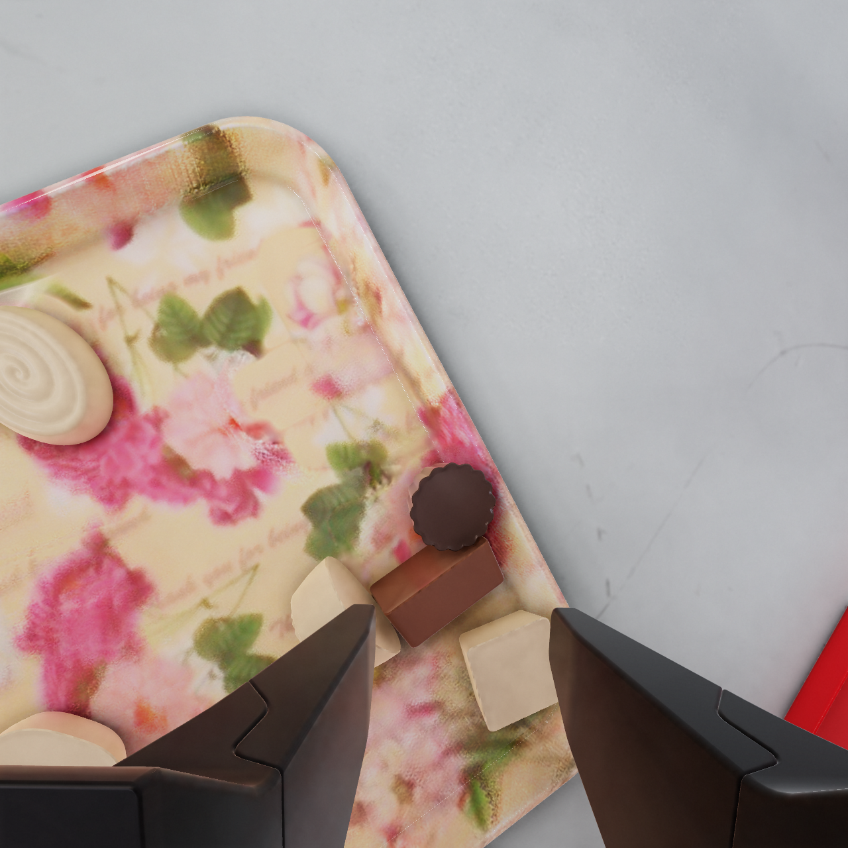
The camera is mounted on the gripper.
the white chocolate seen at <505, 699> separation from fingertips	0.081 metres
horizontal and vertical TCP correction for point <412, 325>	0.009 metres to the left and 0.056 metres up
fingertip distance (the brown chocolate seen at <467, 576>)	0.057 metres
